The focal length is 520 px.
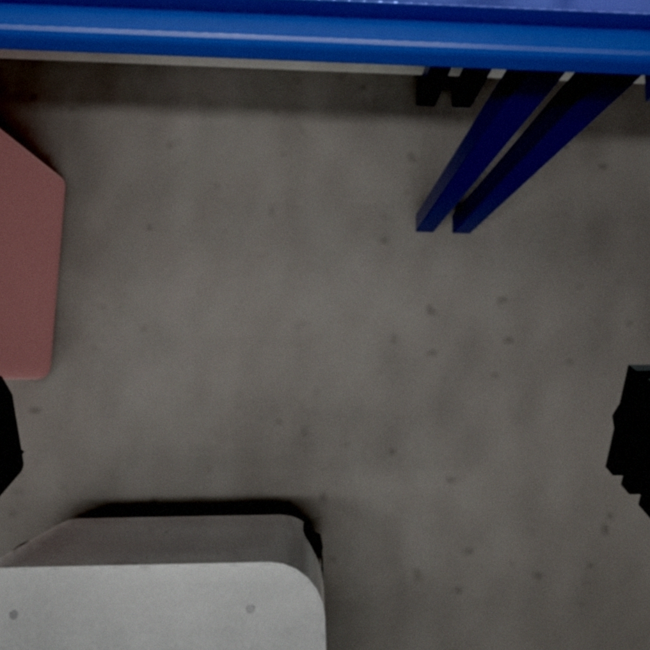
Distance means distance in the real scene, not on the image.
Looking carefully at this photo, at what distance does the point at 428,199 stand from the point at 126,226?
0.637m

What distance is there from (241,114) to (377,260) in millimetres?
443

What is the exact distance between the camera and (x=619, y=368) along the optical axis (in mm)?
1107

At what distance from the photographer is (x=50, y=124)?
1.134 m

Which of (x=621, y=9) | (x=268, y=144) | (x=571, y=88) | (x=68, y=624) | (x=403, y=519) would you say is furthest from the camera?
(x=268, y=144)

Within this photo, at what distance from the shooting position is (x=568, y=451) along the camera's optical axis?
108.7 cm

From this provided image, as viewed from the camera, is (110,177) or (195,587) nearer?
(195,587)

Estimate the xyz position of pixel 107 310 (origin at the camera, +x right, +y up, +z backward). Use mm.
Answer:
(-460, 30, -1095)

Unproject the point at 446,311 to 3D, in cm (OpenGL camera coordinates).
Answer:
(26.1, 2.9, -111.2)

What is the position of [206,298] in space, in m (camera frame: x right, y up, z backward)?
(-0.251, 0.056, -1.103)

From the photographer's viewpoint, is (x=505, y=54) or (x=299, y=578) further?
(x=299, y=578)

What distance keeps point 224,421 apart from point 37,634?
0.464m

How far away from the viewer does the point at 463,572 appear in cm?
105.7

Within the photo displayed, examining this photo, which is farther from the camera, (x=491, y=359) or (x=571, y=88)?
(x=491, y=359)

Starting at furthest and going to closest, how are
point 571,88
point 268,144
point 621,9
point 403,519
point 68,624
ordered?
1. point 268,144
2. point 403,519
3. point 68,624
4. point 571,88
5. point 621,9

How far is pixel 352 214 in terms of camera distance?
3.703 ft

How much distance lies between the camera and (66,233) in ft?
3.642

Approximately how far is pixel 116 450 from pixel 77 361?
20.1cm

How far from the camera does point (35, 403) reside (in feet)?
3.518

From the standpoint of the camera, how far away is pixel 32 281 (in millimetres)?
1004

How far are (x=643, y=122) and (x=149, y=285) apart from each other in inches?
45.43

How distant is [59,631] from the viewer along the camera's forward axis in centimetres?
72.8

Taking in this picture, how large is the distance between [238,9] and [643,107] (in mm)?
1146
